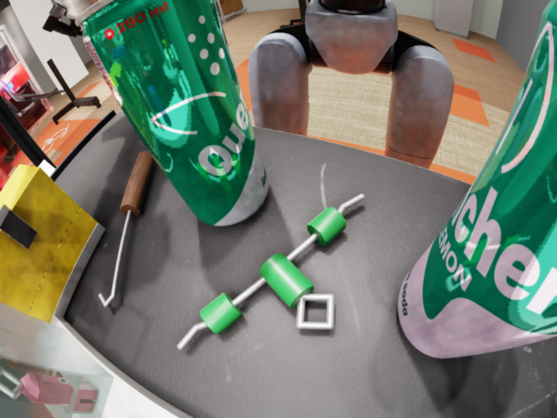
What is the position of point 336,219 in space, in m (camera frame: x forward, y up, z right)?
(0.123, -0.005, 0.029)

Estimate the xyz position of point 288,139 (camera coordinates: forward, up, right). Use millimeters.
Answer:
(187, 54, 7)

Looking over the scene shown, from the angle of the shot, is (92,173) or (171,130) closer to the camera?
(171,130)

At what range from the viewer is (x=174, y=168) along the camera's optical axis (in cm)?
10.2

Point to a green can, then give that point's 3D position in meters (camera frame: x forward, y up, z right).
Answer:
[183, 111], at (0.080, 0.035, -0.034)

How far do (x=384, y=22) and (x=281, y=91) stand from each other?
0.185 meters

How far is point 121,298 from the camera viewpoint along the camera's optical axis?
131mm

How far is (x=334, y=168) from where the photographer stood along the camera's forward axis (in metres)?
0.162

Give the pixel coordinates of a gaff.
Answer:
(134,190)

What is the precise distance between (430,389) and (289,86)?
38.2 centimetres

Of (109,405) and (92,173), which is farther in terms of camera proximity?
(92,173)

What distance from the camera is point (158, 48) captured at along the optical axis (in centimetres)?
5.9

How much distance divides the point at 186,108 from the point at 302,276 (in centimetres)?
8.7

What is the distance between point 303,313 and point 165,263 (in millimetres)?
91

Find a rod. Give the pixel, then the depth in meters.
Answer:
(279, 266), 0.113 meters

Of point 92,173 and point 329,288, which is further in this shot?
point 92,173

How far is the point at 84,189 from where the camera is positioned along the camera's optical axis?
205 millimetres

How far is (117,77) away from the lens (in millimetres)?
63

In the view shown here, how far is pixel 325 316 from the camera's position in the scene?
111mm

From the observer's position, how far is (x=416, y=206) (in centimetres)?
13.5
